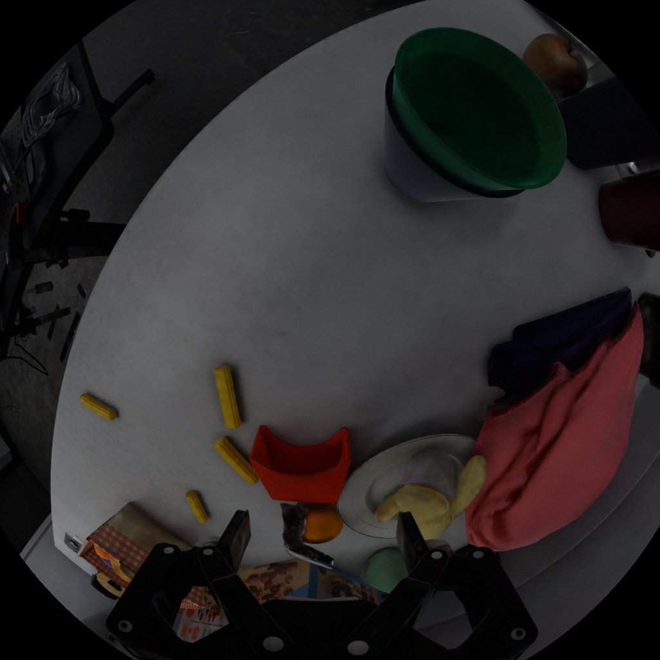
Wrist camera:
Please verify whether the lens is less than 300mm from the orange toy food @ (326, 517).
yep
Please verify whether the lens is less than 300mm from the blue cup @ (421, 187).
yep
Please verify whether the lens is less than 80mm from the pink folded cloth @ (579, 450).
nope
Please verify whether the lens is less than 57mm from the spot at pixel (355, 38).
nope
